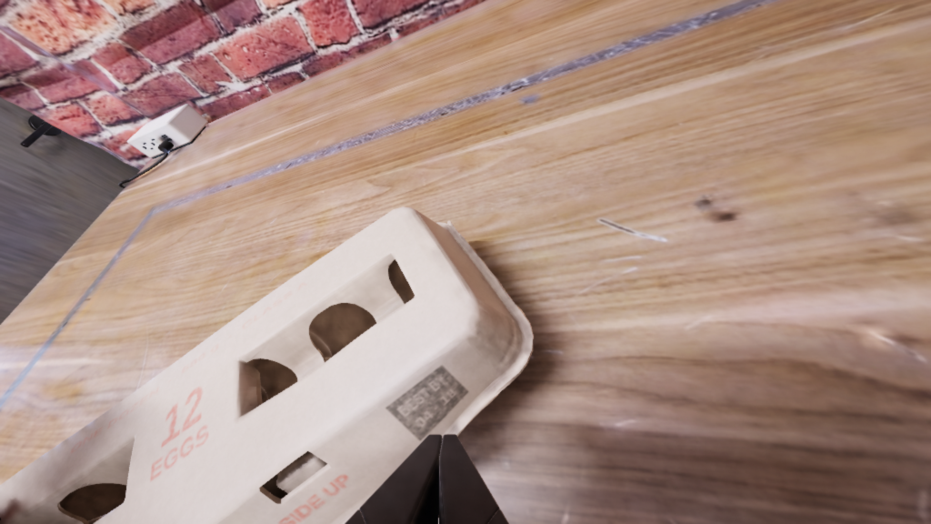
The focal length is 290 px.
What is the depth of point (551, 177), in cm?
21.6
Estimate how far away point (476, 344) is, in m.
0.105
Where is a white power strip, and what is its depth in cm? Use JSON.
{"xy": [183, 131], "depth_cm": 58.1}
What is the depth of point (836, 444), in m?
0.105
